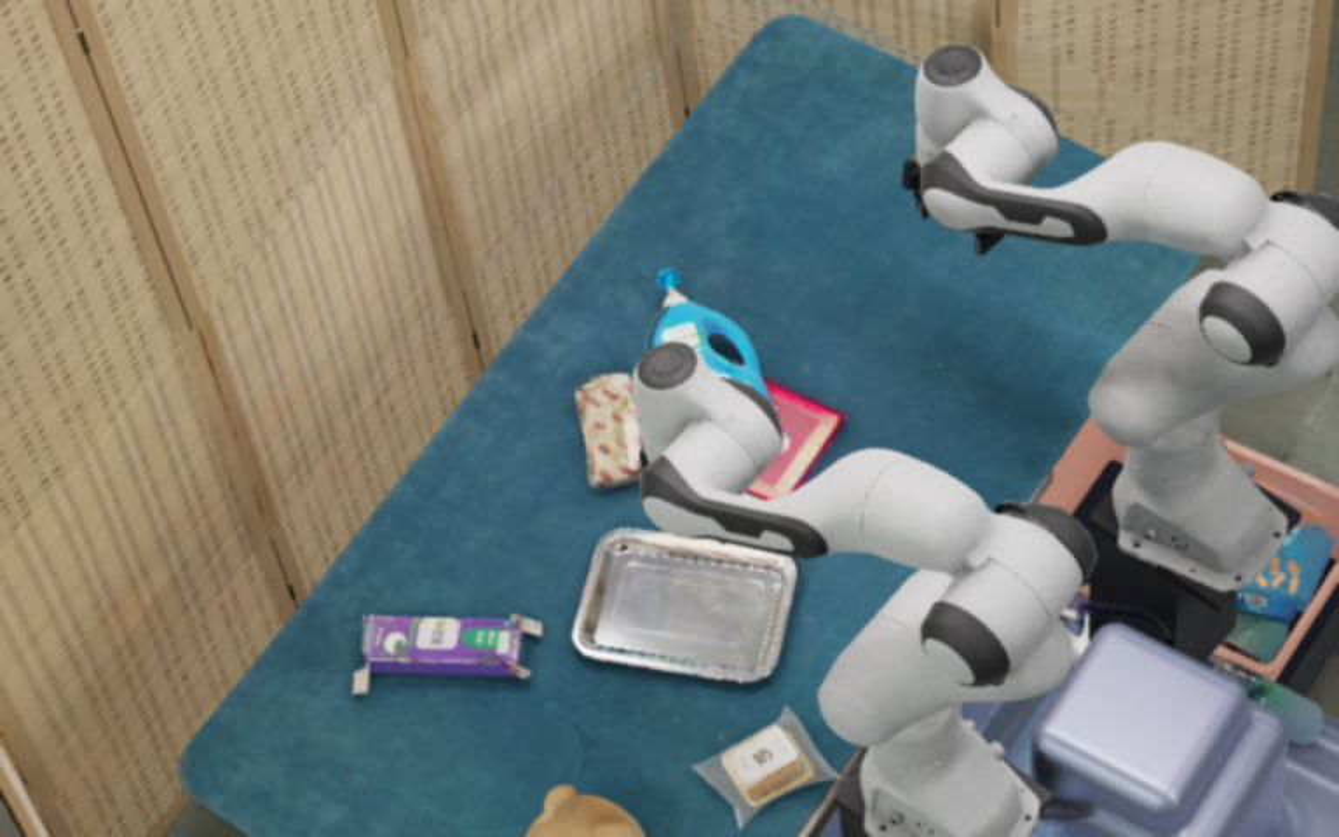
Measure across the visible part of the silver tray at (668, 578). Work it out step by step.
Real size ≈ 26.3 cm
Edge pixels: (584, 588), (787, 621)
Size in pixels = sqrt((787 - 584)^2 + (621 - 588)^2) = 206 px
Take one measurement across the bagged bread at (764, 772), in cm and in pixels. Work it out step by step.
Real size ≈ 12.9 cm
Edge pixels: (725, 798), (812, 741)
Size in pixels = sqrt((812 - 725)^2 + (798 - 741)^2) = 104 px
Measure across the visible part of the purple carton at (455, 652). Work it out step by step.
Real size ≈ 20.0 cm
Edge pixels: (363, 654), (523, 652)
Size in pixels = sqrt((523 - 363)^2 + (654 - 652)^2) = 160 px
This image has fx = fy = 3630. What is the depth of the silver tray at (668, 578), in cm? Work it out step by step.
Distance from the camera = focal length * real size / size in pixels = 3630 * 26.3 / 206 = 463.4 cm
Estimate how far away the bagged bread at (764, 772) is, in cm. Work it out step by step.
Distance from the camera = focal length * real size / size in pixels = 3630 * 12.9 / 104 = 450.3 cm
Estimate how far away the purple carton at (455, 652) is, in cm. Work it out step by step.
Distance from the camera = focal length * real size / size in pixels = 3630 * 20.0 / 160 = 453.8 cm
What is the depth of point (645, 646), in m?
4.555
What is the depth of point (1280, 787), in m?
4.583
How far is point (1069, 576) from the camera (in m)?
3.805
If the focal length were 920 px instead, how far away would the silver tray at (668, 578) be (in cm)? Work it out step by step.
Distance from the camera = focal length * real size / size in pixels = 920 * 26.3 / 206 = 117.5 cm
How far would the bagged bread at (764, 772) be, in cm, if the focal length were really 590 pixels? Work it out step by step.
Distance from the camera = focal length * real size / size in pixels = 590 * 12.9 / 104 = 73.2 cm
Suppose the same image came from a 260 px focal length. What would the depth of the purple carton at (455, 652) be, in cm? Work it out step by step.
Distance from the camera = focal length * real size / size in pixels = 260 * 20.0 / 160 = 32.5 cm
